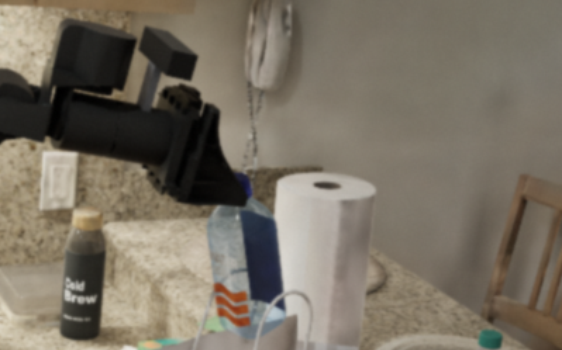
How far is the spot at 333,117 from me, looking through this camera, in m? Answer: 2.59
How far is the spot at 473,31 from me, looking through this camera, in m? Answer: 2.69
How far is the spot at 303,314 from me, looking through this camera, in m? Answer: 1.76
How far is the spot at 507,42 from me, looking through this camera, in m? Answer: 2.75
How far is the spot at 257,92 from me, looking through this camera, in m? Answer: 2.49
How far is the spot at 210,16 from me, looking through this camera, in m? Answer: 2.39
What distance separates the spot at 161,83 from the spot at 303,314, in m? Answer: 0.78
